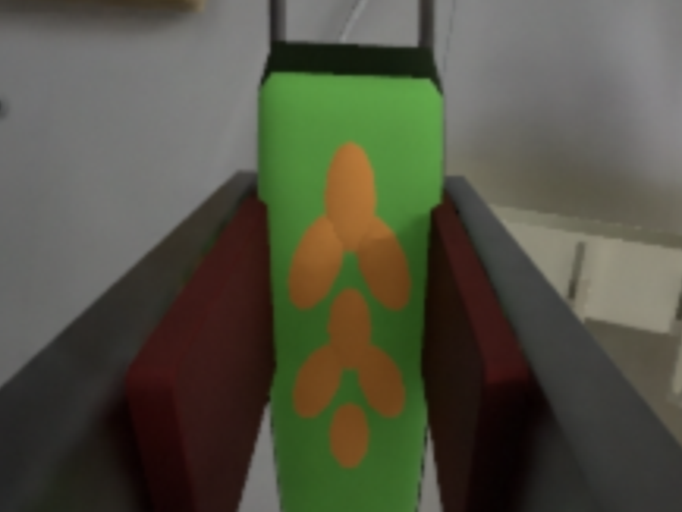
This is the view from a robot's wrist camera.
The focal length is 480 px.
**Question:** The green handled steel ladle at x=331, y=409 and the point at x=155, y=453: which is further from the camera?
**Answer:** The green handled steel ladle at x=331, y=409 sits farther back.

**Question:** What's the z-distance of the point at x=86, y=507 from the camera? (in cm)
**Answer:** It's about 2.8cm away.

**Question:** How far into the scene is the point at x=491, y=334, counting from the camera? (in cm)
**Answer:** I'd say 3.4cm.

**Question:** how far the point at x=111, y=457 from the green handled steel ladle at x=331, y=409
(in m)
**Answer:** Roughly 0.040m in a straight line.

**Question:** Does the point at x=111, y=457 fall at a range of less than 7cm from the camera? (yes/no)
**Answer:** yes

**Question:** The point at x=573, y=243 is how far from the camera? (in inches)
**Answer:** Depth: 6.5in.

